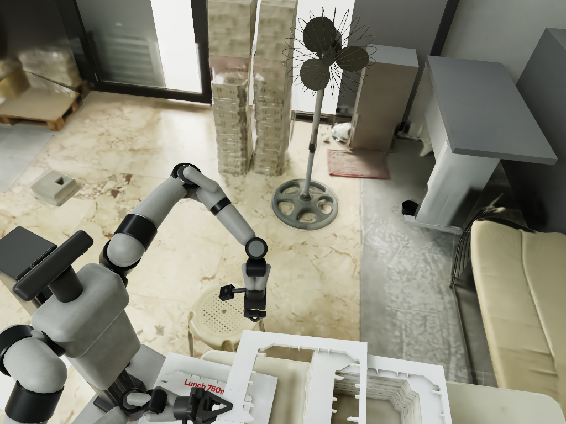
**Range to the grey block at x=50, y=199? [cm]**
260

**Range to the spot at x=232, y=87? [cm]**
246

**Range to the spot at x=252, y=413? [cm]**
116

**Range to the spot at x=328, y=197? [cm]**
279

**Range to the spot at x=538, y=284? [cm]**
191

**Range to the spot at x=128, y=415? [cm]**
98

**How far from the camera would you say the spot at x=396, y=405 is? [cm]**
118

